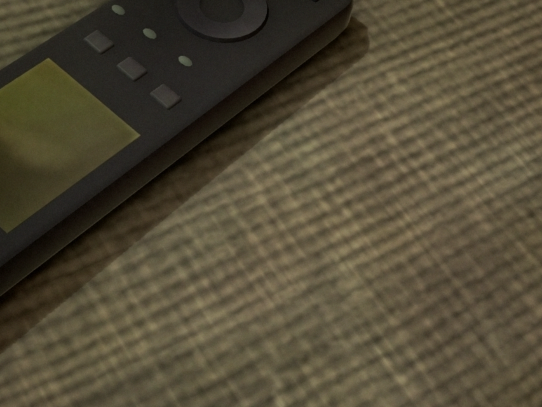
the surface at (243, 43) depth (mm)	311
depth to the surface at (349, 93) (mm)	326
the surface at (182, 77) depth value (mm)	300
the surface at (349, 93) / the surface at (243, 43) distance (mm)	39
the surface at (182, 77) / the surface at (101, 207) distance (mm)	48
